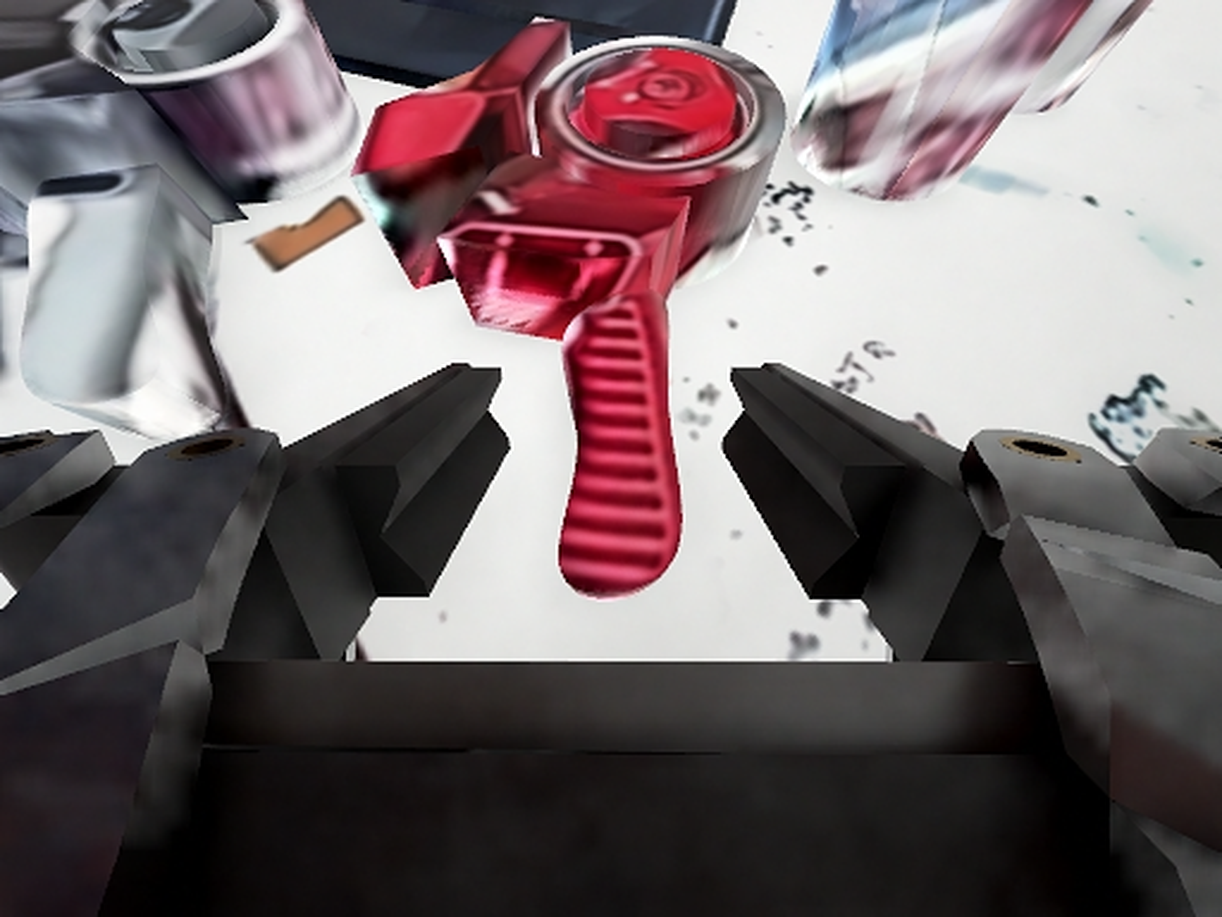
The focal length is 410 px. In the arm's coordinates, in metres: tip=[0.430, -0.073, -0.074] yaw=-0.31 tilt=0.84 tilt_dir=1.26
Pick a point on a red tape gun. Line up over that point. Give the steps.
Red tape gun: at (576, 146)
Going straight down, the gripper lands at: (615, 441)
Offset right in the image: about -0.014 m
Offset up in the image: about 0.113 m
Image right, in the arm's axes = (cos(yaw), sin(yaw)) = (cos(-0.31), sin(-0.31)) = (0.952, -0.305)
Image up, in the arm's axes = (-sin(yaw), cos(yaw)) = (0.305, 0.952)
Move = offset right * image right + offset up * image up = -0.014 * (0.952, -0.305) + 0.113 * (0.305, 0.952) = (0.021, 0.112) m
Goal = tip + move = (0.430, -0.073) + (0.021, 0.112) = (0.451, 0.039) m
Distance to move = sqrt(0.021^2 + 0.112^2) = 0.114 m
Lined up to begin with (within 0.02 m)? 0.114 >= 0.02, so no
